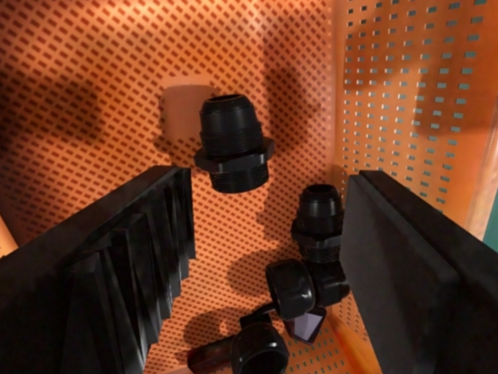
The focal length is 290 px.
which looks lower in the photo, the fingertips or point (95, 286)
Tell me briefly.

Point (95, 286) is lower in the photo.

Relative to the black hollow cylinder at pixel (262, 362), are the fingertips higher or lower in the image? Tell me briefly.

The fingertips are higher in the image.

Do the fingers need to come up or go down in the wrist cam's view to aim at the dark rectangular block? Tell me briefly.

I'd say down.

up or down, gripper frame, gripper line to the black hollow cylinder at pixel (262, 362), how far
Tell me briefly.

Offset is 0.163 m down.

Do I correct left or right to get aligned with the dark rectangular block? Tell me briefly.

Left, judging by the image.

